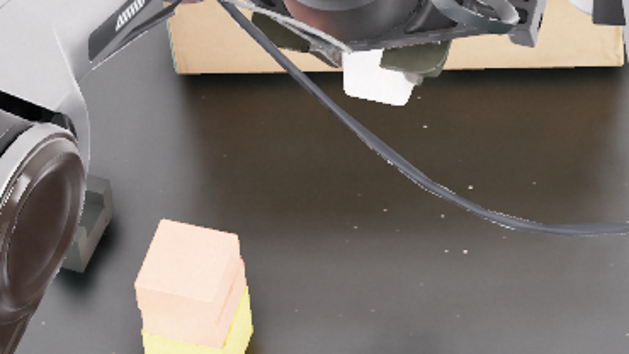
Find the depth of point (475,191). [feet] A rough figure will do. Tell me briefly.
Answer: Roughly 6 ft.
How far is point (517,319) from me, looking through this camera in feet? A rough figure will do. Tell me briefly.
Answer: Somewhere near 6 ft.
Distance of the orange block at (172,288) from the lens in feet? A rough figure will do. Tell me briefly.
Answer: Roughly 6 ft.
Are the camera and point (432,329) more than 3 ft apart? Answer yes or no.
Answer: yes
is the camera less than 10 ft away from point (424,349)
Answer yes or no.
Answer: yes
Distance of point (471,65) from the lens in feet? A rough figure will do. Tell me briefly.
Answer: About 6 ft from the camera.
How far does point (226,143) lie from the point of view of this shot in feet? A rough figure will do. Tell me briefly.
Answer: Depth: 6 ft.
